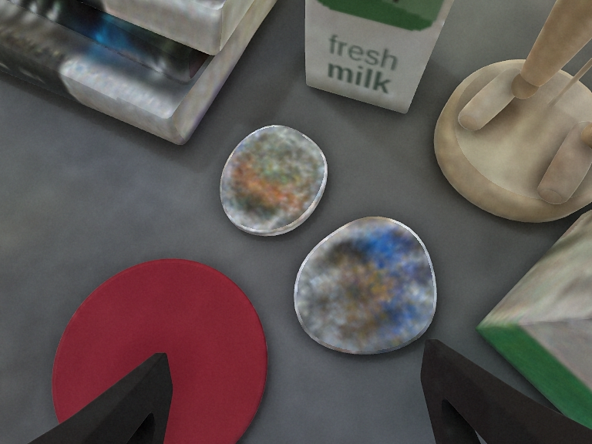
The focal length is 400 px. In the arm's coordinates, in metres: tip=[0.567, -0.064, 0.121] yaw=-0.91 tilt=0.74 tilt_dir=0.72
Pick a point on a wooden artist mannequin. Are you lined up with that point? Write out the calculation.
Wooden artist mannequin: at (496, 156)
Going straight down, the gripper lands at: (301, 360)
Offset right in the image ≈ 0.085 m
Offset up in the image ≈ 0.081 m
Image right, in the arm's axes = (cos(yaw), sin(yaw)) = (cos(-0.91), sin(-0.91)) = (0.614, -0.790)
Image up, in the arm's axes = (-sin(yaw), cos(yaw)) = (0.790, 0.614)
Move = offset right × image right + offset up × image up = 0.085 × (0.614, -0.790) + 0.081 × (0.790, 0.614) = (0.116, -0.017) m
Target = tip + move = (0.567, -0.064) + (0.116, -0.017) = (0.683, -0.081) m
Distance to move = √(0.116² + (-0.017)²) = 0.117 m
Lined up (within 0.02 m)? 0.117 ≥ 0.02, so no
